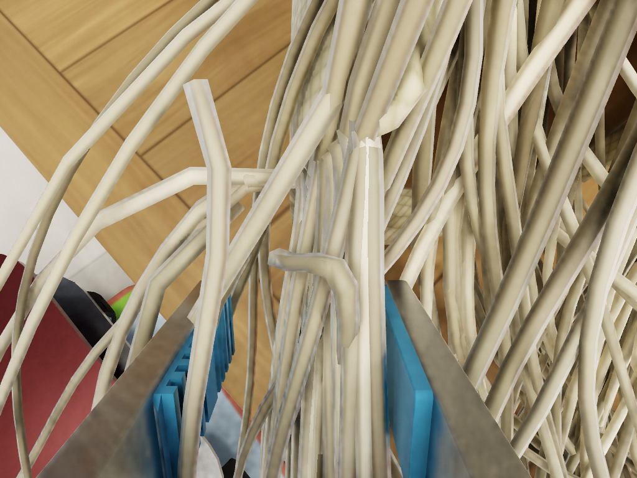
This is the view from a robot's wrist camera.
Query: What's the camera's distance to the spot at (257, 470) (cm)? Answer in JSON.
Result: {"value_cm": 60.6}
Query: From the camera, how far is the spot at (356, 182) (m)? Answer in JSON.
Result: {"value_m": 0.067}
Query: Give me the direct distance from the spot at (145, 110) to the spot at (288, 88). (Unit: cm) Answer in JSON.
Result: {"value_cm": 27.2}
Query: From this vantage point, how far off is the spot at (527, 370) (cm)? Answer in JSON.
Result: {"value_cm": 11.5}
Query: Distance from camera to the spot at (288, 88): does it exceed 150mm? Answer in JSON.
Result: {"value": false}
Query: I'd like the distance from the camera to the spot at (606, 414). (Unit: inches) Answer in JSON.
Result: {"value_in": 5.5}
